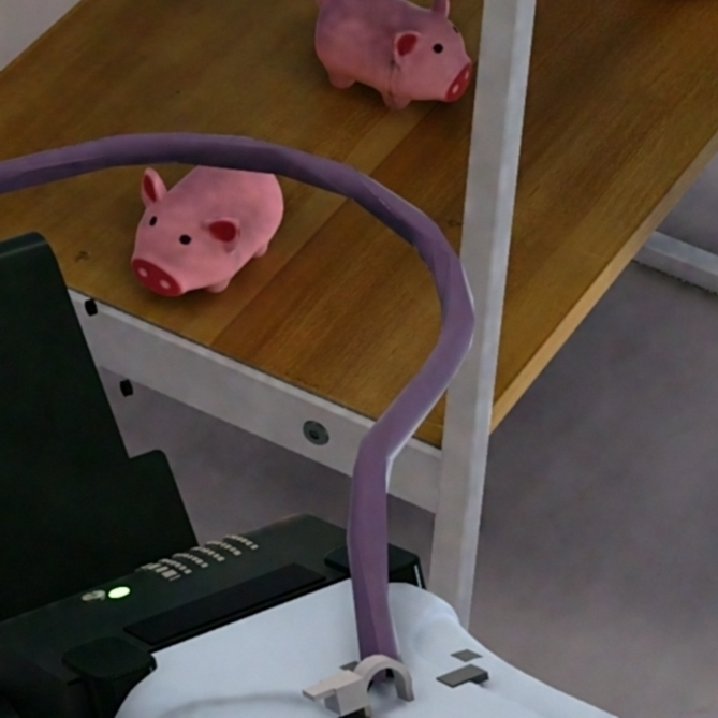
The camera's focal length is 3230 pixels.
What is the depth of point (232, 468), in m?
1.089
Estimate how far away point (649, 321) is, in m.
1.159
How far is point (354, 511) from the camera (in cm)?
53.8
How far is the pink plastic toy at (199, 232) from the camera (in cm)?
93.0
